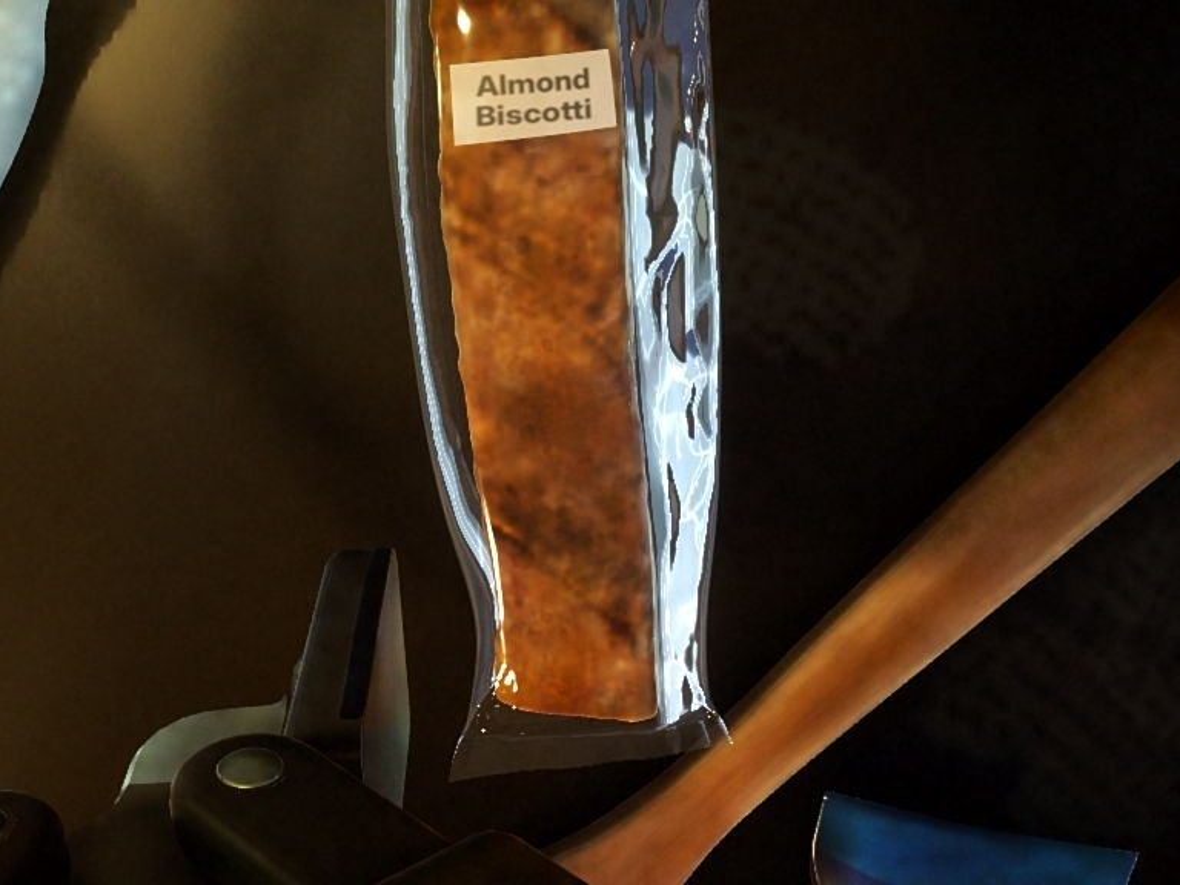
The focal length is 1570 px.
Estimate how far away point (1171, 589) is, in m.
0.25
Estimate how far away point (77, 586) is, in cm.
24.8
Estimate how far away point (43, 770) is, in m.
0.26
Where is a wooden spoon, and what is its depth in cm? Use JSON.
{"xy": [1080, 481], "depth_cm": 23.3}
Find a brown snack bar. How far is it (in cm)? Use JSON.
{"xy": [558, 427], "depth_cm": 21.7}
